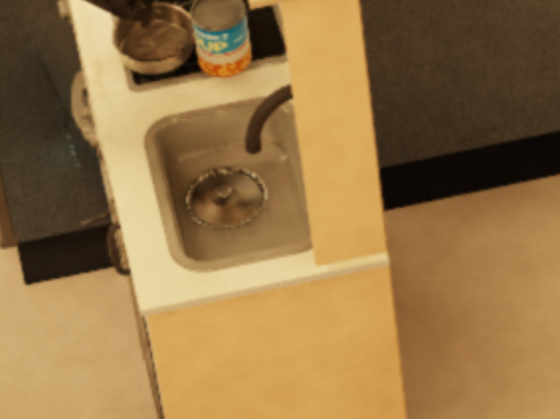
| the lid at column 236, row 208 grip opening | 10 centimetres |
